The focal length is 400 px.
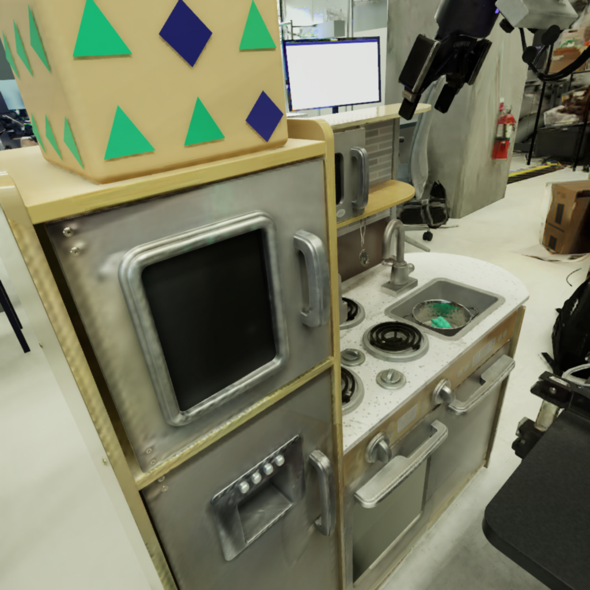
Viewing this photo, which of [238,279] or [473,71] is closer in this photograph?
[238,279]

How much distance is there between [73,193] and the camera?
0.881 ft

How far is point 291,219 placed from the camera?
1.292 ft

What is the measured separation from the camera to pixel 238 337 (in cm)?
39.6

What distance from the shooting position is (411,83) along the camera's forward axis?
20.75 inches

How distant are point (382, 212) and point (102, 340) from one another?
2.925 ft

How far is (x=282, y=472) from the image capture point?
0.55 m

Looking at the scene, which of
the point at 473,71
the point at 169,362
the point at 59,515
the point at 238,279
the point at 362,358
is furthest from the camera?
the point at 59,515

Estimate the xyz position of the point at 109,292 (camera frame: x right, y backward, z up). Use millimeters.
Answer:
(-137, -299, 1)

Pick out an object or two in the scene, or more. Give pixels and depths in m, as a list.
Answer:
- oven knob (376, 451): 0.660 m
- tap spout (392, 224): 0.908 m
- faucet (391, 287): 1.010 m

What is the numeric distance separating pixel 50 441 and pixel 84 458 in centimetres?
18.3

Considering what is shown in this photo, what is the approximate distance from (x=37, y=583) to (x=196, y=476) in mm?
957

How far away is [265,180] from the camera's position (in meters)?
0.36

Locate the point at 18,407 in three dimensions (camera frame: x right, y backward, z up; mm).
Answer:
(-1092, -1594, -442)

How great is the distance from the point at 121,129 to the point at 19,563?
1.28 metres

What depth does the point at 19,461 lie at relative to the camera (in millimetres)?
1352

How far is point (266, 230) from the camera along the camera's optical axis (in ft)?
1.20
